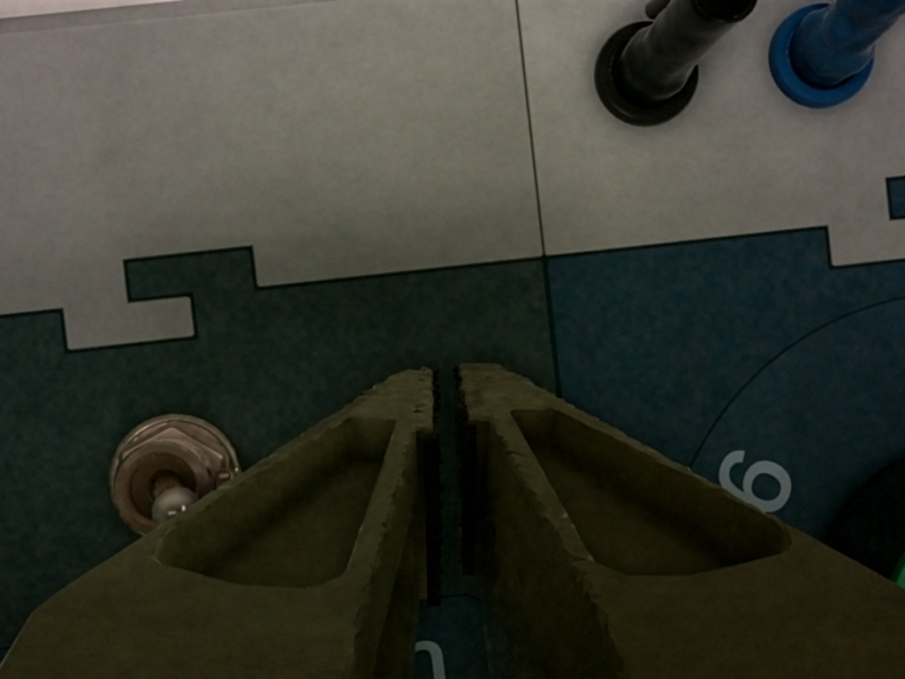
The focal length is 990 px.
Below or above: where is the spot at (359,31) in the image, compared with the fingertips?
Above
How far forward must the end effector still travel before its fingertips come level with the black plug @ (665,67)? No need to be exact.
2 cm
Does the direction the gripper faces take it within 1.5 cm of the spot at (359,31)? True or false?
False
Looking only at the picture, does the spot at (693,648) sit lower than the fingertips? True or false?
True
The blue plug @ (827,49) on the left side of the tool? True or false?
False
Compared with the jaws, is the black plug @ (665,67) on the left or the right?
Right
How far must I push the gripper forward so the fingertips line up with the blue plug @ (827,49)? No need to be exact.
3 cm
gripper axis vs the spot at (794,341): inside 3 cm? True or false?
False
